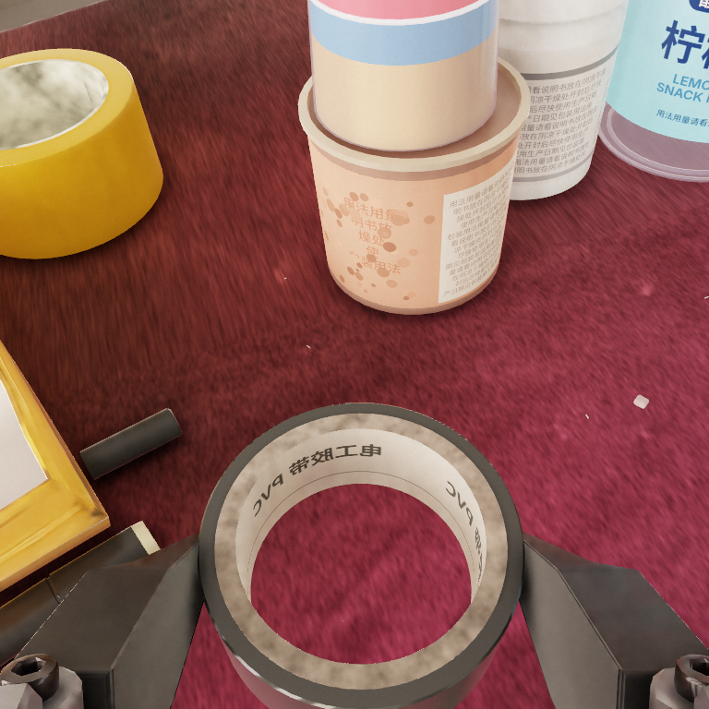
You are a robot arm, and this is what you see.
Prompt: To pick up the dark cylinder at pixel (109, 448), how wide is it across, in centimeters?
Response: 1.2 cm.

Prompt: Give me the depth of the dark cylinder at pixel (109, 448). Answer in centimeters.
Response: 26.5 cm.

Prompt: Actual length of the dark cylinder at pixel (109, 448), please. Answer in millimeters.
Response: 36 mm.

